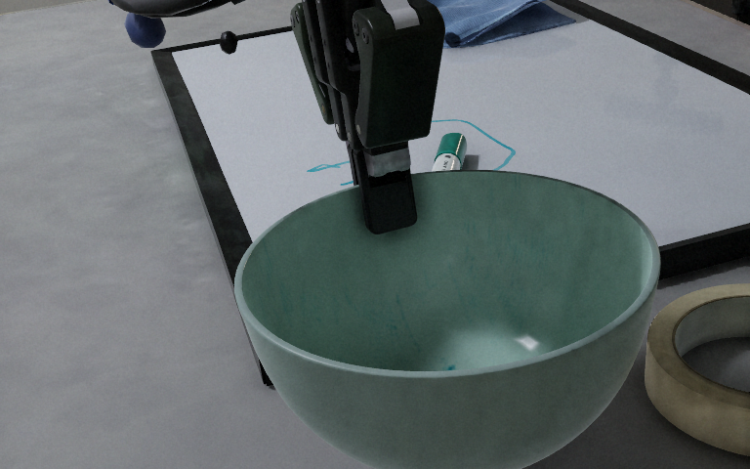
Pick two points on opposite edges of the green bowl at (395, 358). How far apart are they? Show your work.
True span ≈ 13.0 cm
Edge pixels: (243, 319), (649, 319)
Span in the image = 649 - 243 = 406 px
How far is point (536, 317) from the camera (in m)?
0.39
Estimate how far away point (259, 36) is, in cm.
97.7
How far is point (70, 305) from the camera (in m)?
0.56
